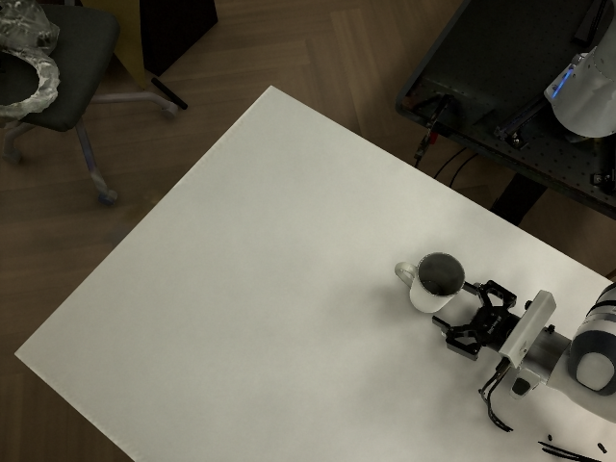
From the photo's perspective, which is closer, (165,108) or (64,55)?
(64,55)

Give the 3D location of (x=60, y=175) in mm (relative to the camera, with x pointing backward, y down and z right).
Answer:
(-2000, -213, -954)

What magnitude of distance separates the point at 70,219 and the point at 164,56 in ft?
2.540

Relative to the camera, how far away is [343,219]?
3.626 ft

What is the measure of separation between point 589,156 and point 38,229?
178.3 centimetres

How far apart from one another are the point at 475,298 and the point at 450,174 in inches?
41.57

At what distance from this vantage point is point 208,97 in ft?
7.084

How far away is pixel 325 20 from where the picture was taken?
7.689ft

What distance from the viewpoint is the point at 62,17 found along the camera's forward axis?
68.46 inches

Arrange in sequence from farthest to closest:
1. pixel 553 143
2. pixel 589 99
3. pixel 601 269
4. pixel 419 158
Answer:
pixel 601 269 → pixel 419 158 → pixel 553 143 → pixel 589 99

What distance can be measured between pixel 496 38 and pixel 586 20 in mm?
218

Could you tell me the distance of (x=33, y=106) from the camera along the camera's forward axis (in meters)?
1.538

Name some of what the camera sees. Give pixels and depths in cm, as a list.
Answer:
- gray chair [83,74]: 165.6 cm
- bag [47,70]: 159.3 cm
- white mug [433,287]: 102.7 cm

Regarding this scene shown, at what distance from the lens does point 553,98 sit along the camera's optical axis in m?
1.085

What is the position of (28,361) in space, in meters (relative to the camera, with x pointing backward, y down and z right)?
(-0.986, 0.248, -0.531)

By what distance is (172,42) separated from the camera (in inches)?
84.61

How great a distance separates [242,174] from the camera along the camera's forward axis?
115.5 cm

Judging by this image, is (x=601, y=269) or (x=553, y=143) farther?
(x=601, y=269)
